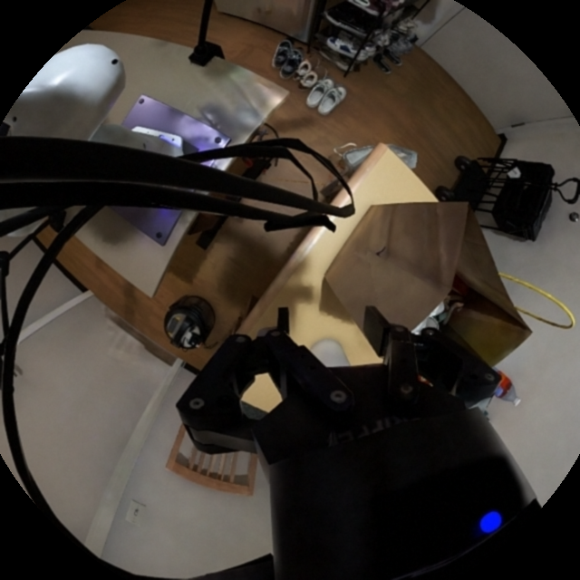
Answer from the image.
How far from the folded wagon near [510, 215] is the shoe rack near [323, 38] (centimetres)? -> 139.8
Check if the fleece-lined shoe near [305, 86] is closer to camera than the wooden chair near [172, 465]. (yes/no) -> no
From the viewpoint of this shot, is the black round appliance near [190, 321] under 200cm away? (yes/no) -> yes
